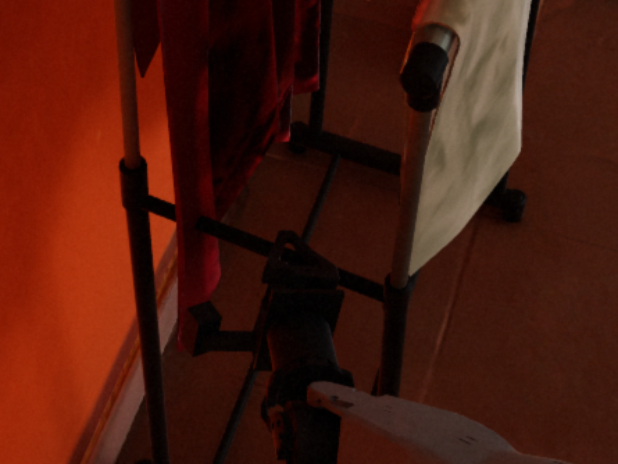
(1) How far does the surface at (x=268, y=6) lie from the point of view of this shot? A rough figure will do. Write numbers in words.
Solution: One hundred twenty-six centimetres.
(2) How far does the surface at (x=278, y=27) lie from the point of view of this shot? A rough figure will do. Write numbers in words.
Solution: One hundred thirty-seven centimetres.
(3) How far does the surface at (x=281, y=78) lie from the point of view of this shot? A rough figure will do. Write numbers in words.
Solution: One hundred forty-four centimetres.
